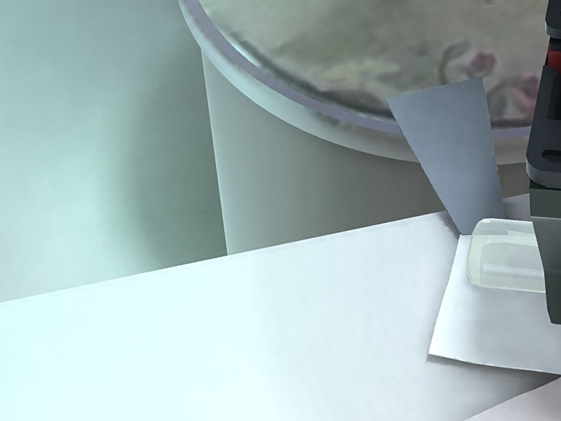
Who's farther from the camera here, the torn battery packet at <475, 322> or the surface at <221, 119>?

The surface at <221, 119>.

Tell me the distance between the torn battery packet at <475, 322> and the surface at <504, 117>.

1.4 ft.

What's the range from the camera to the surface at <544, 392>?

2.7 ft.

Depth to the surface at <466, 30>, please.

4.2 ft.

Does the surface at <291, 215> fall at a range of less than 10 ft from the camera?

Yep.

Guess how far the surface at <504, 117> is from the lens.

4.1 ft.

How far away does the surface at <373, 120> sit from the point where this was shot?

4.1 ft.

